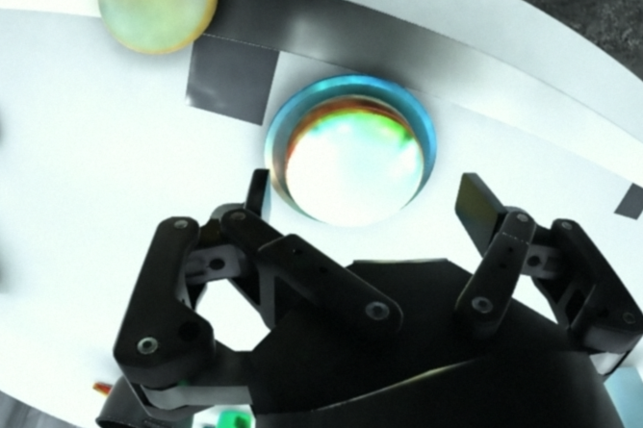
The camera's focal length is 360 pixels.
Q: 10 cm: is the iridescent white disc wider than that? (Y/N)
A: N.
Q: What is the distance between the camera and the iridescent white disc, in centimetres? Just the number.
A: 18.0
